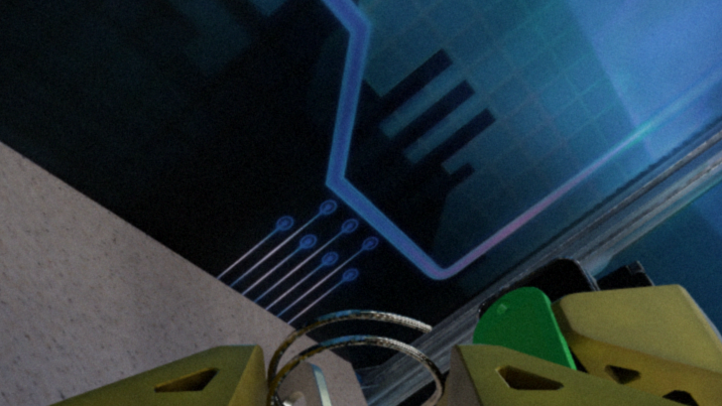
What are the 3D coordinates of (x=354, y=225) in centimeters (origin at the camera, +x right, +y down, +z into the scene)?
(-0.6, 2.2, 75.7)

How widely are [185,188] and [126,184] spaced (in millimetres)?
49

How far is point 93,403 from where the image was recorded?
0.247 ft

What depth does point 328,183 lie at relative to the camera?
2.335 ft

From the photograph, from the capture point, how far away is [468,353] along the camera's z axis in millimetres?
86

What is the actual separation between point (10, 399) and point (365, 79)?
1.218 ft

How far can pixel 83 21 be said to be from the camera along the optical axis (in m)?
0.543

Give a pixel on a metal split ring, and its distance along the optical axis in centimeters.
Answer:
[360, 314], 8.9 centimeters

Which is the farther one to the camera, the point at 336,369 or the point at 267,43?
the point at 336,369

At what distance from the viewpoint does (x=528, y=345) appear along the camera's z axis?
17.0 cm

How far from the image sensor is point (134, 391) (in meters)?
0.078

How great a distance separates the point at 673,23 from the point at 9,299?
1.995 ft

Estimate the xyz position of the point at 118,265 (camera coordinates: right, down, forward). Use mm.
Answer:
(-187, 48, 599)

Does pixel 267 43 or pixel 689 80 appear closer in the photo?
pixel 267 43

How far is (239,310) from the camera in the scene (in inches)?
28.86

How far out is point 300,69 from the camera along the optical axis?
627 mm

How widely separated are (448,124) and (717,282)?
32.1cm

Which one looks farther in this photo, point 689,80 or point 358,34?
point 689,80
